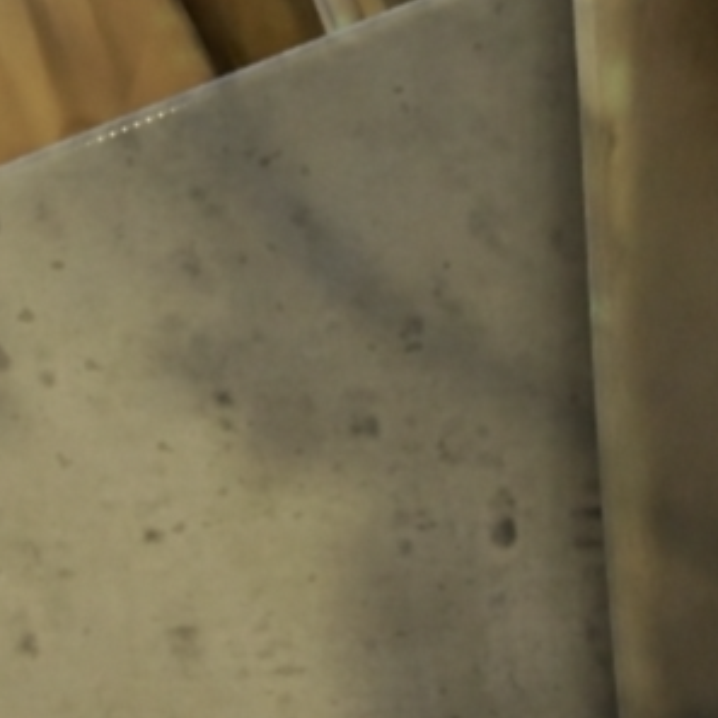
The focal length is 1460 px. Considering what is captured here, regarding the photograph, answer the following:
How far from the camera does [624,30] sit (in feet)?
0.50

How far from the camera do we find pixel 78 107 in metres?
0.28

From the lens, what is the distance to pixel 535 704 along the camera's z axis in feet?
0.60

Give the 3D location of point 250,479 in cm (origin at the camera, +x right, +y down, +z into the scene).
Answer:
(-1.3, 1.4, 17.6)

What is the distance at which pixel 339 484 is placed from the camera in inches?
6.94

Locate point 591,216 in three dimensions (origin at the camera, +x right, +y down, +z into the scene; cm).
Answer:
(2.6, -1.6, 16.0)

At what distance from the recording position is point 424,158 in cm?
16.8

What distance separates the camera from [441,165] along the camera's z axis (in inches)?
6.62

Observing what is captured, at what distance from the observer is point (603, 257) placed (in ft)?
0.52

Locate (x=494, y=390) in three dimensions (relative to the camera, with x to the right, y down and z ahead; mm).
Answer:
(16, 4, 173)

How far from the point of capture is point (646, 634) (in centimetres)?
16.6

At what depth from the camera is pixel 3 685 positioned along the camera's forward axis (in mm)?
182
